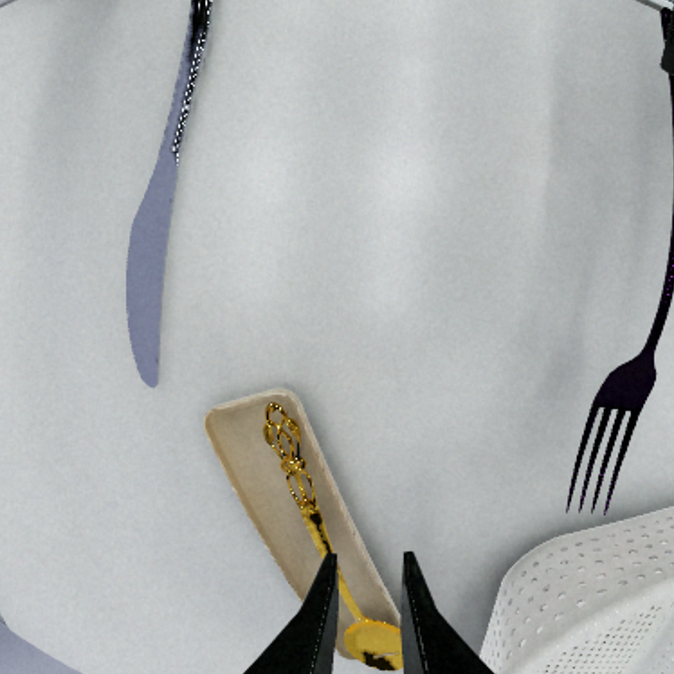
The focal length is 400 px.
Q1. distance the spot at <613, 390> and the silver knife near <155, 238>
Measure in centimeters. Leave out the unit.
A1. 21.4

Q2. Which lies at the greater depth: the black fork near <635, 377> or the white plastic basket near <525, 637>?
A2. white plastic basket

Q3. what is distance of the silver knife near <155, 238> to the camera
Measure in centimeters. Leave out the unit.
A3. 18.4

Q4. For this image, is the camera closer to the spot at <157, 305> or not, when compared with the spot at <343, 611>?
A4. yes

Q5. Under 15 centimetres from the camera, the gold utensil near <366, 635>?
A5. no

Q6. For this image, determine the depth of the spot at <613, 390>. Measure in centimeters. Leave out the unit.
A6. 12.5

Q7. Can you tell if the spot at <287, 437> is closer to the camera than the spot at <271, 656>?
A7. no

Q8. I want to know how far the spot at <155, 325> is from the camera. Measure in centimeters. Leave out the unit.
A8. 19.3

